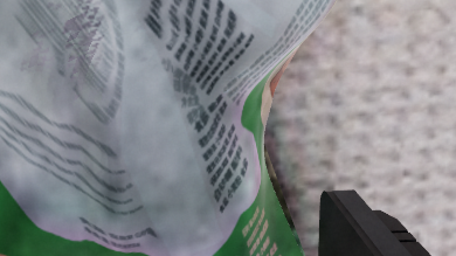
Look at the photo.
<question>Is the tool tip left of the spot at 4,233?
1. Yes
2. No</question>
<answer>2</answer>
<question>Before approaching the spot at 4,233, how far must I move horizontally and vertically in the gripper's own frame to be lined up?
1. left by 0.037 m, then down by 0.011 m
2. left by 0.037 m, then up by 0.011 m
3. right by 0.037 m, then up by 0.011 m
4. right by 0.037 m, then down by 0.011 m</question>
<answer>1</answer>
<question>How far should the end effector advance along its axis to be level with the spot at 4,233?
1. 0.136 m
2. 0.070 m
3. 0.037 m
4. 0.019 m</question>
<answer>4</answer>
